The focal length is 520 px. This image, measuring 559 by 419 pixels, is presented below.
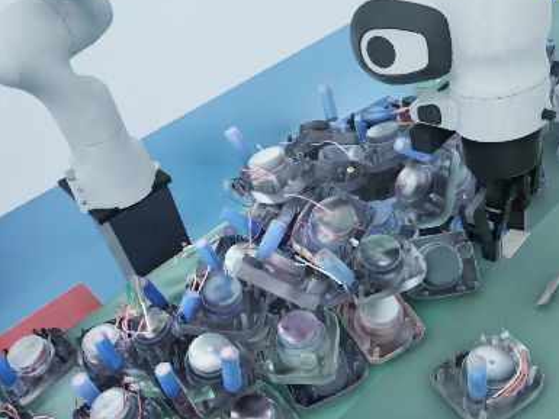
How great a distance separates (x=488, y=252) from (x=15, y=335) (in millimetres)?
1092

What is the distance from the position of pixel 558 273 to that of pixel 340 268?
1.123ft

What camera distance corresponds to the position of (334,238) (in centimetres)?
69.1

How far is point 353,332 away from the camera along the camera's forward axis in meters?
0.701

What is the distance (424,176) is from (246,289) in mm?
288

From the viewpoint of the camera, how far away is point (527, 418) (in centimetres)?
59.0

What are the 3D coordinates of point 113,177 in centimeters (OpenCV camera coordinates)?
(-31.5, -5.8, 99.1)

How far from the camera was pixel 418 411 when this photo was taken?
2.027ft

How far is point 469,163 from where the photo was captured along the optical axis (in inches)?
21.43

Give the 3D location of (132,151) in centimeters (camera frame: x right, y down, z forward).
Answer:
(-28.4, -11.0, 101.1)

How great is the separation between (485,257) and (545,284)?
190 millimetres

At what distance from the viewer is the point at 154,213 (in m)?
1.070

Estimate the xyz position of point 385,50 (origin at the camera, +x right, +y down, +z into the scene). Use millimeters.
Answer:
(99, -148, 494)

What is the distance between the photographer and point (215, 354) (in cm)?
61.7

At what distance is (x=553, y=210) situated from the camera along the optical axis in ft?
2.734

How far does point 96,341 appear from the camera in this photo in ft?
2.183

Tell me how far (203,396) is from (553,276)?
0.514 metres
